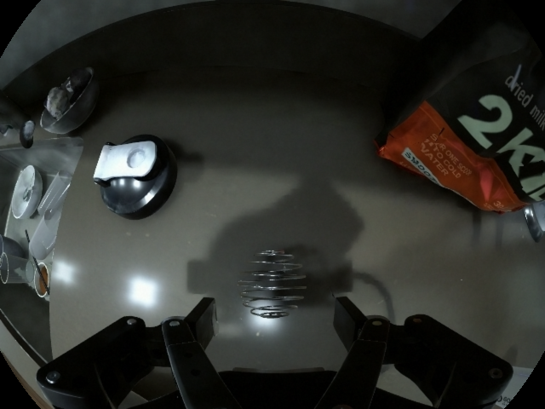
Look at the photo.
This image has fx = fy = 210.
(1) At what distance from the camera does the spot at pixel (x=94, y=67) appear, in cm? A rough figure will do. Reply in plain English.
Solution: The spot at pixel (x=94, y=67) has a depth from the camera of 23 cm.
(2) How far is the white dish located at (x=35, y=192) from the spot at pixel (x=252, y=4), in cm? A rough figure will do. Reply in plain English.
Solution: The distance from the white dish located at (x=35, y=192) to the spot at pixel (x=252, y=4) is 72 cm.
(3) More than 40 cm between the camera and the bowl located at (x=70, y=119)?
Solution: nope
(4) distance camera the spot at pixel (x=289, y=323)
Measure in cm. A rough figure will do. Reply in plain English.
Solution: From where the picture was taken, the spot at pixel (x=289, y=323) is about 17 cm away.
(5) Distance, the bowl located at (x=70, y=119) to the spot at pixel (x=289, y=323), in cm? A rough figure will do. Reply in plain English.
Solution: The direct distance between the bowl located at (x=70, y=119) and the spot at pixel (x=289, y=323) works out to 39 cm.
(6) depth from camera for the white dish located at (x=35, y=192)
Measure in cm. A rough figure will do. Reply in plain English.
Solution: From the lens, the white dish located at (x=35, y=192) is about 34 cm away.
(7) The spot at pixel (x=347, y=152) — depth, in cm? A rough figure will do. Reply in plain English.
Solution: The photo places the spot at pixel (x=347, y=152) at a depth of 22 cm.
